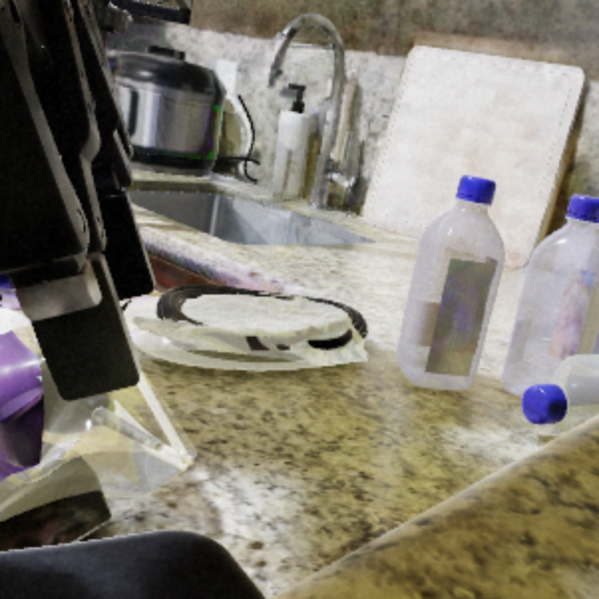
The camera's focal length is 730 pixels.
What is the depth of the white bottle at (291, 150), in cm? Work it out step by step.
Actual size ≈ 24.5 cm
Edges: (286, 200), (299, 83)
Size in pixels = sqrt((299 - 286)^2 + (200 - 83)^2) = 118 px
Distance from the camera = focal length * actual size / size in pixels = 730 * 24.5 / 118 = 151.6 cm
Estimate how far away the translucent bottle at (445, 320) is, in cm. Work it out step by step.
Actual size ≈ 15.8 cm
Edges: (430, 387), (473, 203)
Size in pixels = sqrt((473 - 430)^2 + (387 - 203)^2) = 189 px
Distance from the camera = focal length * actual size / size in pixels = 730 * 15.8 / 189 = 61.0 cm
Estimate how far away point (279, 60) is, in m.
1.367
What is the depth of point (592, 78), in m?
1.237
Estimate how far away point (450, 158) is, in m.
1.369
